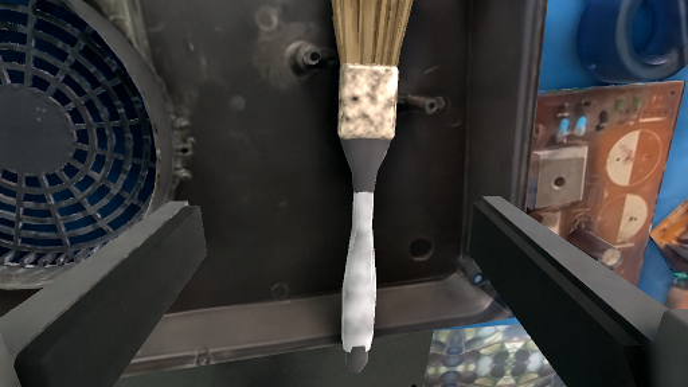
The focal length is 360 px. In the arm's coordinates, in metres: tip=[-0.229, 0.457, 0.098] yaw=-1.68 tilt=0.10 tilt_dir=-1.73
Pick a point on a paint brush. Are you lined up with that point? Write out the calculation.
Paint brush: at (376, 69)
Spot straight below the gripper: (316, 148)
Offset right in the image ≈ 0.024 m
Offset up in the image ≈ 0.034 m
Image right, in the arm's axes = (cos(yaw), sin(yaw)) = (cos(-1.68), sin(-1.68)) = (-0.109, -0.994)
Image up, in the arm's axes = (-sin(yaw), cos(yaw)) = (0.994, -0.109)
Move = offset right × image right + offset up × image up = 0.024 × (-0.109, -0.994) + 0.034 × (0.994, -0.109) = (0.031, -0.028) m
New position = tip + move = (-0.229, 0.457) + (0.031, -0.028) = (-0.198, 0.429) m
Distance to move = √(0.031² + (-0.028)²) = 0.042 m
Lined up (within 0.02 m)? 0.042 ≥ 0.02, so no
